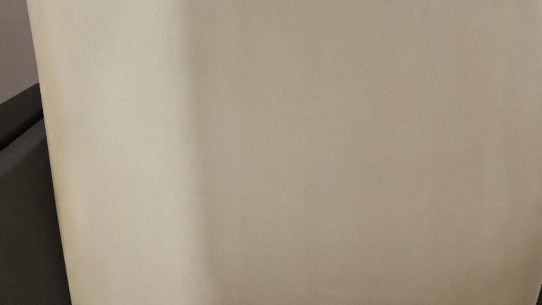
**Could you check if the spot at pixel (x=495, y=55) is closer to the camera than 5.3 cm?**
Yes.

**please estimate depth for the spot at pixel (x=204, y=224)
Give it in cm.**
3.1

**How far is the spot at pixel (x=91, y=159) to the spot at pixel (x=298, y=201) (cm)?**
1.7

